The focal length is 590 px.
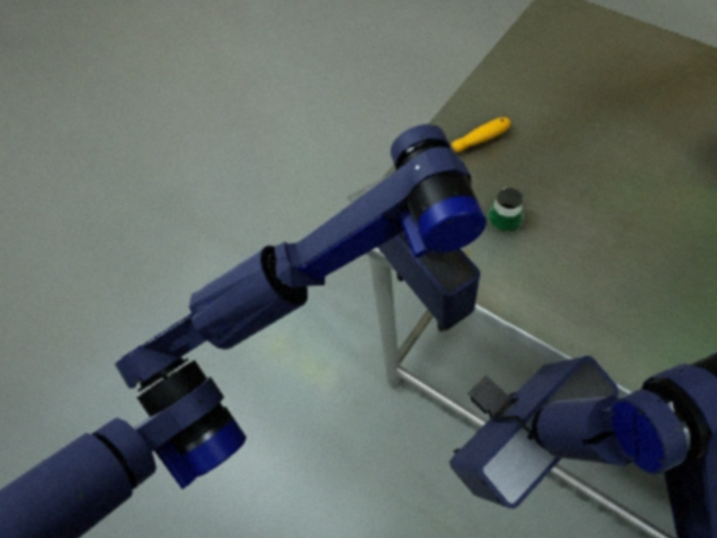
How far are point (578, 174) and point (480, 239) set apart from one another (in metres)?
0.21

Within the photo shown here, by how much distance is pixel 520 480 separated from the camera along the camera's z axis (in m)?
0.48

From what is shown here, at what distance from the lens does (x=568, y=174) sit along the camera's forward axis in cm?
96.4

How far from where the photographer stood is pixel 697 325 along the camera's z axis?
0.81 meters

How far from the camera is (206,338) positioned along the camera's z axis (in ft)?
1.85

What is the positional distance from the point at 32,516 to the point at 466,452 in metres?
0.36

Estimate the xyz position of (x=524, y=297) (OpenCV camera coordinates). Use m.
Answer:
(0.250, 0.042, 0.861)

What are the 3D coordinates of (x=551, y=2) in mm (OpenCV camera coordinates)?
(399, -551, 1182)

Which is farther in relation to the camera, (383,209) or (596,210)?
(596,210)

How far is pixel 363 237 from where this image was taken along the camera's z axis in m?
0.50

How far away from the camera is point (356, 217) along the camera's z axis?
494 millimetres

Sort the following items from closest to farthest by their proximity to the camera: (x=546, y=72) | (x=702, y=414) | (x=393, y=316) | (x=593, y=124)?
(x=702, y=414) → (x=593, y=124) → (x=546, y=72) → (x=393, y=316)

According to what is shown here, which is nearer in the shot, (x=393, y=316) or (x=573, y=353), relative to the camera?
(x=573, y=353)

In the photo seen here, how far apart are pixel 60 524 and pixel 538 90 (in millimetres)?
973

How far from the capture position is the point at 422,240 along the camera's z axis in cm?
46.1

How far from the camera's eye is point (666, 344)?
2.638 ft

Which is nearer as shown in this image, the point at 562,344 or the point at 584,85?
the point at 562,344

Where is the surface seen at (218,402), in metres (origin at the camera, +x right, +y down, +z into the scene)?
(-0.141, 0.136, 0.611)

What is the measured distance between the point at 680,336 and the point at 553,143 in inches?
15.31

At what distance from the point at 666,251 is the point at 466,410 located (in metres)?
0.73

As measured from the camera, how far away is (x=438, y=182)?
45.5 cm

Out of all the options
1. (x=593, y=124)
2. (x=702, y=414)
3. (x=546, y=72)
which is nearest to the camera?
(x=702, y=414)

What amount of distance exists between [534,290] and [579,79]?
0.47 metres
